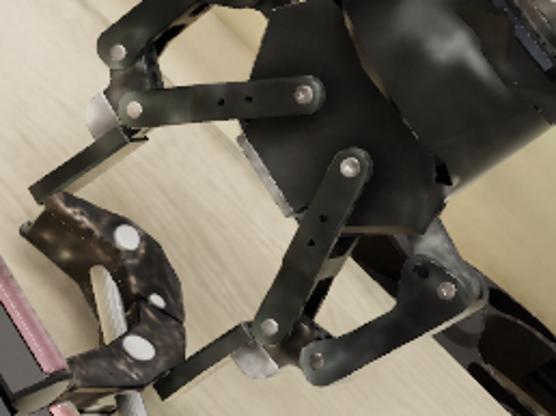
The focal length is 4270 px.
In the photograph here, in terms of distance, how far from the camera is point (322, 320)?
144.8 centimetres

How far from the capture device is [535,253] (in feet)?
5.71

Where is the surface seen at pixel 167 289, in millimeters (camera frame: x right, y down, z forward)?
(-35, 26, 1359)

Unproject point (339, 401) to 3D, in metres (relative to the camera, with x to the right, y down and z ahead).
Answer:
(0.021, 0.065, 1.433)

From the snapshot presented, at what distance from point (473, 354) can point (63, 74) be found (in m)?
0.32

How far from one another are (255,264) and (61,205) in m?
0.11

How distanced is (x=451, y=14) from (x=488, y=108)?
32mm

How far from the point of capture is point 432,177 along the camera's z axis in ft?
4.32

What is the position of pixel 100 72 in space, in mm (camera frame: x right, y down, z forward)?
(-60, -46, 1440)

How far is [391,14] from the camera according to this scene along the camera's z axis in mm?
1296

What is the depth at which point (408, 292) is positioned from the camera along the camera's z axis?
1.32 metres

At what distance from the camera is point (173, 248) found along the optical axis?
1419mm

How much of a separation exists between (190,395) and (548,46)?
0.19 metres

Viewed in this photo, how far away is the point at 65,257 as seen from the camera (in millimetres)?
1362

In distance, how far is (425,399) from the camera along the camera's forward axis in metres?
1.46

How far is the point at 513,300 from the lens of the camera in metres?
1.72
